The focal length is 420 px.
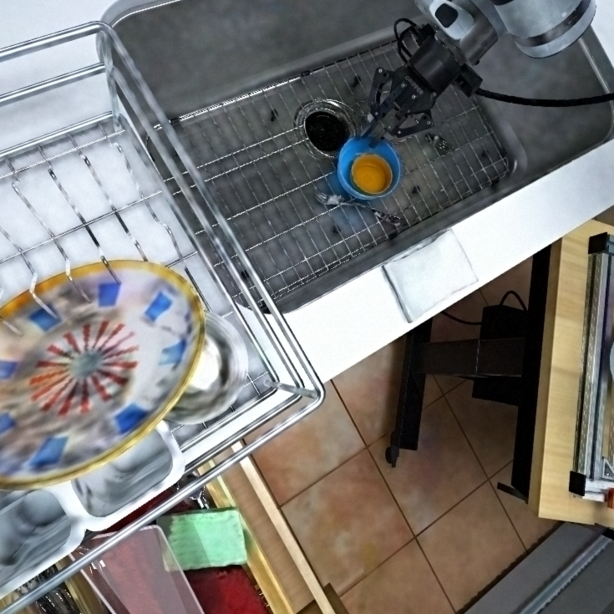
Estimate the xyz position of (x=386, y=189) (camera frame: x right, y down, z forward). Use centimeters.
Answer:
(14.3, -21.3, 76.0)

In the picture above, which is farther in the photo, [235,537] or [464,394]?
[464,394]

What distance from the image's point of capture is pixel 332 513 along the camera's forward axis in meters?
1.39

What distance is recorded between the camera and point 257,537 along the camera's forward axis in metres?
0.64

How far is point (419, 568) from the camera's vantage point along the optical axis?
144.4 centimetres

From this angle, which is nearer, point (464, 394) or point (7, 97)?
point (7, 97)

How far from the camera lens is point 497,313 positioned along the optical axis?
54.17 inches

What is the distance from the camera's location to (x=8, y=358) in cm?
36.2

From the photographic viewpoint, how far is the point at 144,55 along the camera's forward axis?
0.57 m

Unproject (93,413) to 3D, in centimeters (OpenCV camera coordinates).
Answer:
(-16.5, 8.2, 32.1)

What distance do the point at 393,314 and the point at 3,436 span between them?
0.41 metres

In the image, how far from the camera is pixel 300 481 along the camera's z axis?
1.38 metres

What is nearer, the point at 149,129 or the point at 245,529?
the point at 149,129

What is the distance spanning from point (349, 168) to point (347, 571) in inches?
50.34

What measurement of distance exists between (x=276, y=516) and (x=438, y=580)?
4.062 ft

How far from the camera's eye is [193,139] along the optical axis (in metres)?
0.73

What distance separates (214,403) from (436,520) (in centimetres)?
137.5
